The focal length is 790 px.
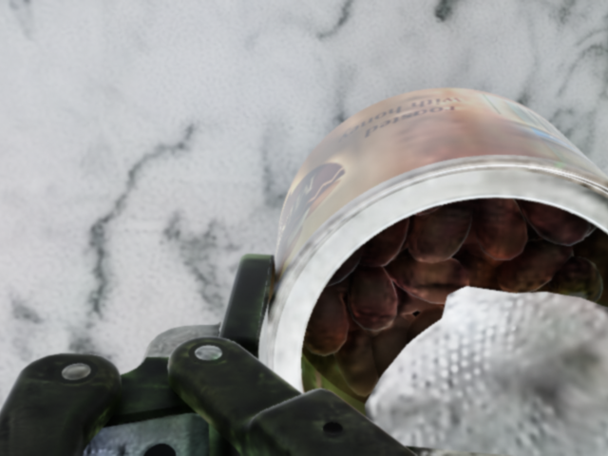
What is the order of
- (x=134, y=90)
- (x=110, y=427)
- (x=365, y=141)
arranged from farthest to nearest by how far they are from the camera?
(x=134, y=90)
(x=365, y=141)
(x=110, y=427)

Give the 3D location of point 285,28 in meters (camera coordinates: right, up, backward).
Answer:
(-0.005, 0.059, -0.234)

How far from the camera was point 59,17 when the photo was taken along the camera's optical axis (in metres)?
0.230

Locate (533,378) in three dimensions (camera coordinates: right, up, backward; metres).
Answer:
(0.050, -0.033, -0.172)

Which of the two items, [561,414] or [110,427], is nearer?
[110,427]

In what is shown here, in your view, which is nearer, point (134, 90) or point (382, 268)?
point (382, 268)

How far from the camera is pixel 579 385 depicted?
6.64 inches

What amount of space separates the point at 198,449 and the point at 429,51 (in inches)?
6.19

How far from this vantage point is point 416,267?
178 millimetres

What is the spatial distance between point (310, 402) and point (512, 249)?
0.089 m

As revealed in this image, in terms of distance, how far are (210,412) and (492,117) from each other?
90mm

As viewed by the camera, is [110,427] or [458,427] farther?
[458,427]

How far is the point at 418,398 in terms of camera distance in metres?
0.166

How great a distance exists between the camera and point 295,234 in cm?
15.7

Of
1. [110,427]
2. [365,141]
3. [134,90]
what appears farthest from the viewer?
[134,90]

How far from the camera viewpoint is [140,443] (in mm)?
114

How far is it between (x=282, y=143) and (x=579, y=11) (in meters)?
0.100

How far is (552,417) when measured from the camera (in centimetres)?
16.8

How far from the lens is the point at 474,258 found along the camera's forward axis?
179mm

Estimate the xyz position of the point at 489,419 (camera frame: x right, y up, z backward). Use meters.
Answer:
(0.040, -0.041, -0.168)

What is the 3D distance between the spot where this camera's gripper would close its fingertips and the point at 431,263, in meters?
0.007

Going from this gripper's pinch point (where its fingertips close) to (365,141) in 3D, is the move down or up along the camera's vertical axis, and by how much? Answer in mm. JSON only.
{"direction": "up", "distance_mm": 30}

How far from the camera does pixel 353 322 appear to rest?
0.609ft

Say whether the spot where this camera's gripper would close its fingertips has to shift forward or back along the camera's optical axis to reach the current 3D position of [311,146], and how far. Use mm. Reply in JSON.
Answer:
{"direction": "forward", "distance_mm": 63}

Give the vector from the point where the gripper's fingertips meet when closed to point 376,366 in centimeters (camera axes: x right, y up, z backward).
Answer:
(-1.8, -2.2, -1.4)

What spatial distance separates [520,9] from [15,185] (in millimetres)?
160

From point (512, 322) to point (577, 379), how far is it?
19mm
